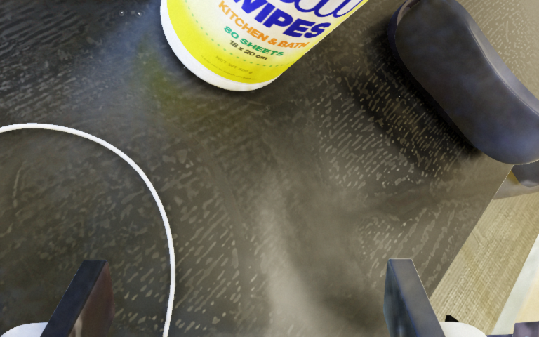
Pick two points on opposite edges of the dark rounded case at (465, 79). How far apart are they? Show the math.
Physical size ≈ 19.1 cm
Edges: (404, 2), (531, 162)
Size in the image = √((531 − 404)² + (162 − 2)²) = 204 px
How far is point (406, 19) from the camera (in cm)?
42.1
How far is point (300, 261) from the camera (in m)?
0.372
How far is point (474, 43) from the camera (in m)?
0.394
